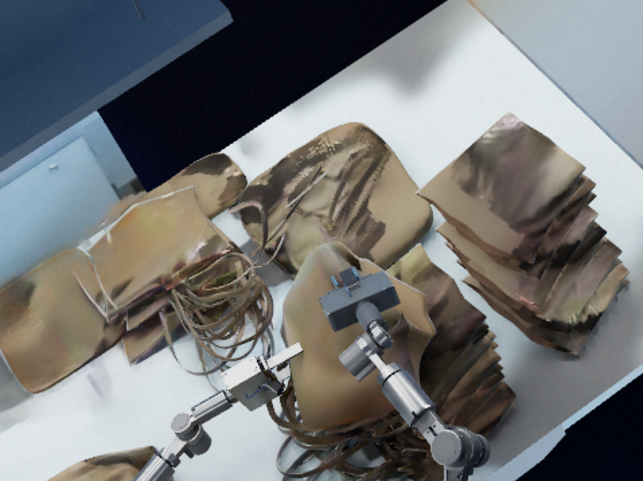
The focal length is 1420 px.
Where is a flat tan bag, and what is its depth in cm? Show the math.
Position in the image: (62, 307)
Edges: (3, 354), (102, 289)
Apparent size = √((102 − 3)² + (354 − 289)²) = 118 px
Real size ≈ 29.6 cm
Distance from the camera = focal length × real size / apparent size = 1420 × 29.6 / 118 = 356.2 cm
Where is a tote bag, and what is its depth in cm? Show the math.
Position in the image: (163, 246)
Edges: (98, 280), (204, 213)
Apparent size = √((204 − 98)² + (280 − 213)²) = 125 px
Real size ≈ 32.1 cm
Distance from the camera = focal length × real size / apparent size = 1420 × 32.1 / 125 = 364.7 cm
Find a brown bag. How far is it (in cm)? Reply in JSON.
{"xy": [483, 371], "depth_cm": 317.2}
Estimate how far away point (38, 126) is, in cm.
198.0
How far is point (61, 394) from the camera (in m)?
3.546
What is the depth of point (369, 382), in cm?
296.5
